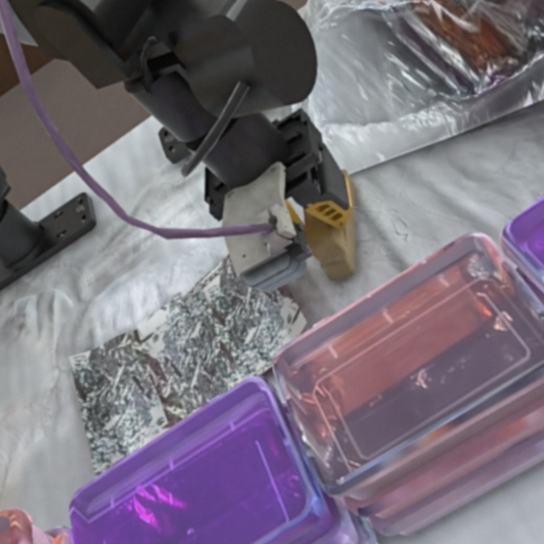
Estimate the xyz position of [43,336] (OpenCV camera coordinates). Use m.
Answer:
(-0.256, 0.076, 0.808)

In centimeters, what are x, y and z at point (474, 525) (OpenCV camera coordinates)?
(13.8, 17.3, 43.7)

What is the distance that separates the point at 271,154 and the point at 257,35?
0.382 feet

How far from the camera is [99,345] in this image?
75.0 cm

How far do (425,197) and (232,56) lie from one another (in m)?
0.286

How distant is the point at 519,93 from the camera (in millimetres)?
629

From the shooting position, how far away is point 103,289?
0.804 metres

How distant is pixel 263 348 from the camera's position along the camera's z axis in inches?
24.18

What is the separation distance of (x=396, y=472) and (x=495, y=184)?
0.323 m

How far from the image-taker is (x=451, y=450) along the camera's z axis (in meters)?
0.391

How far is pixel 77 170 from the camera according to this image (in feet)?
1.417

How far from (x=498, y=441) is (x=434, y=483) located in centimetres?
5.3

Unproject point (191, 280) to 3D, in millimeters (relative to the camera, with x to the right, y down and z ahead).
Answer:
(-83, 11, 738)

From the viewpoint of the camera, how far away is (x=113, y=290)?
2.607 feet

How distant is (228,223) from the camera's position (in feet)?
1.665

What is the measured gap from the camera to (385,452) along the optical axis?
367 millimetres
